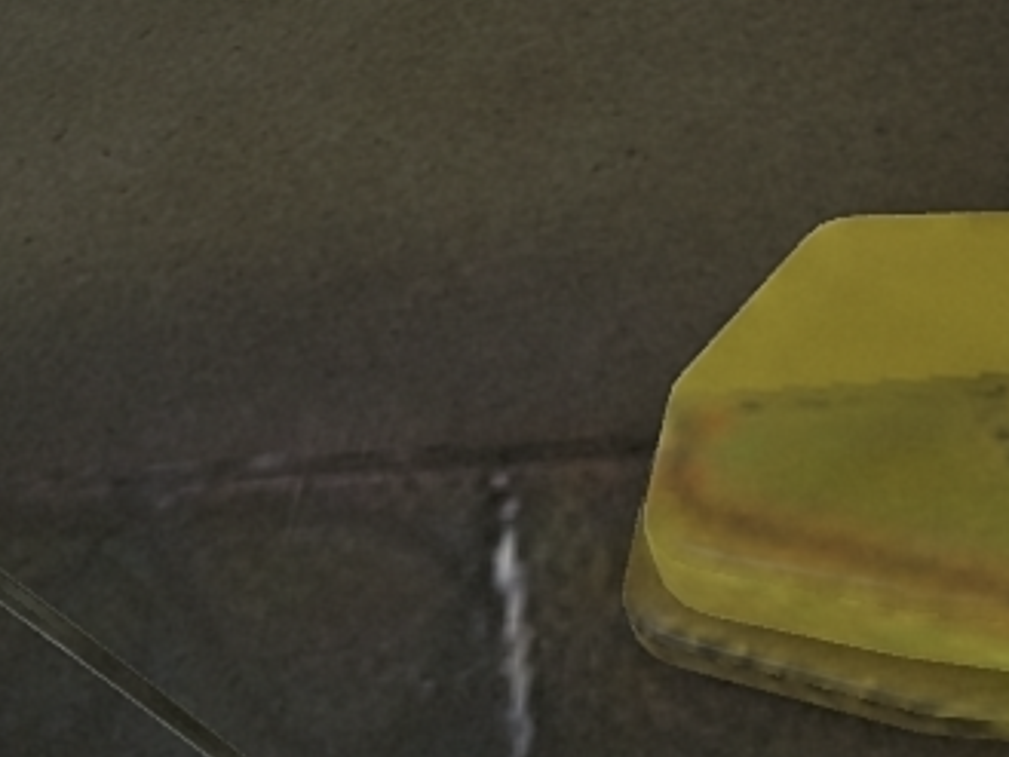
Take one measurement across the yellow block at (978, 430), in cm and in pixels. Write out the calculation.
True span ≈ 23.6 cm
Endpoints: (953, 735), (997, 212)
Apparent span = √((997 - 953)² + (735 - 212)²) = 525 px
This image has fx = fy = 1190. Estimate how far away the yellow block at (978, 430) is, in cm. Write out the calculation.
Distance from the camera = focal length · true span / apparent span = 1190 · 23.6 / 525 = 53.5 cm
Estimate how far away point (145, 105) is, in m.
0.902
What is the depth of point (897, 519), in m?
0.471
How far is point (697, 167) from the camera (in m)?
0.747
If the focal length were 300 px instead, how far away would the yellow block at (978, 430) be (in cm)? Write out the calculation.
Distance from the camera = focal length · true span / apparent span = 300 · 23.6 / 525 = 13.5 cm
